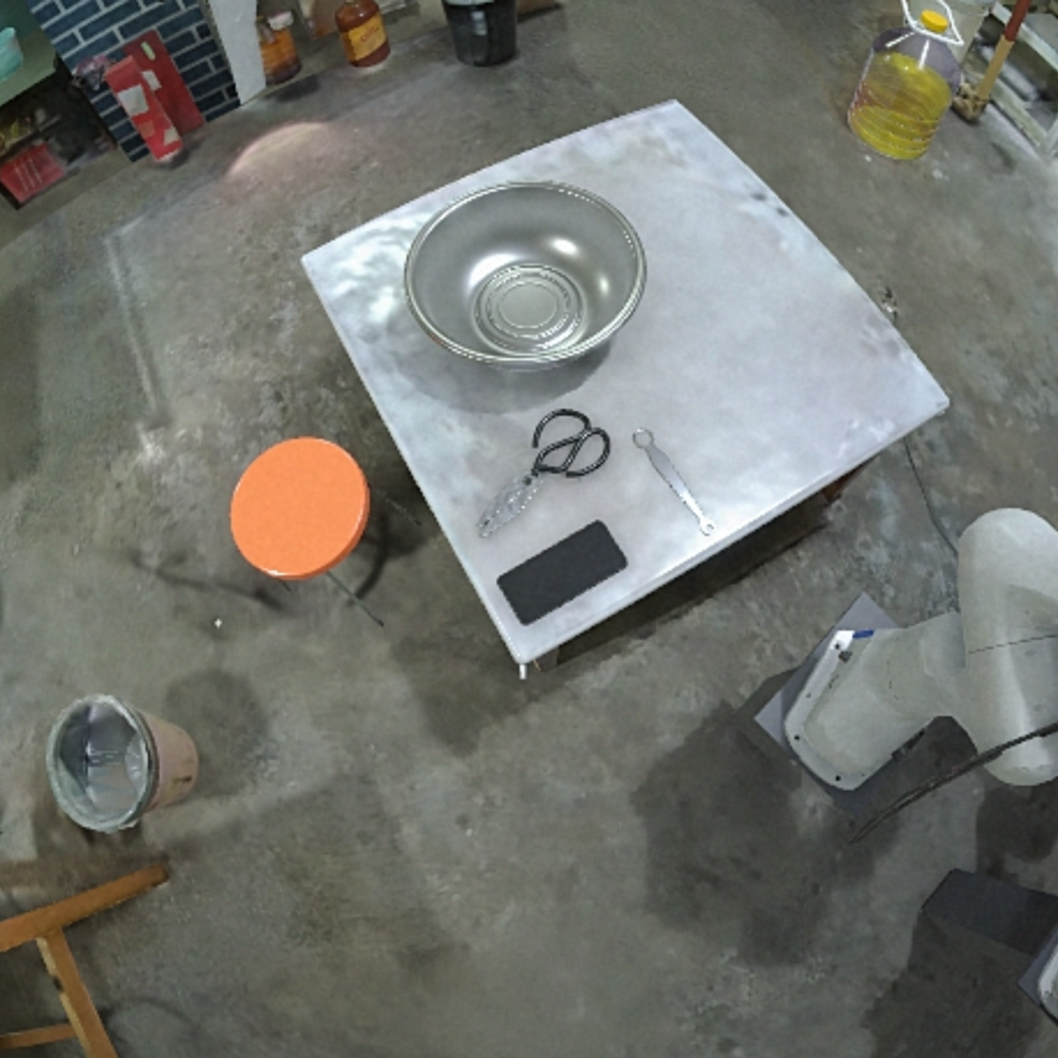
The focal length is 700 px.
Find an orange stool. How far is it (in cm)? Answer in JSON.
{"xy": [310, 502], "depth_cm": 113.0}
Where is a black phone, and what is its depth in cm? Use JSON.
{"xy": [587, 562], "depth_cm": 92.6}
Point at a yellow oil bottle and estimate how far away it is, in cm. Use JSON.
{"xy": [913, 77], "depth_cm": 138.6}
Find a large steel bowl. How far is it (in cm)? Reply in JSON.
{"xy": [513, 306], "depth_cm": 104.7}
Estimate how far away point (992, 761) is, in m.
0.505
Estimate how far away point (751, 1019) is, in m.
1.154
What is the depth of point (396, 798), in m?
1.322
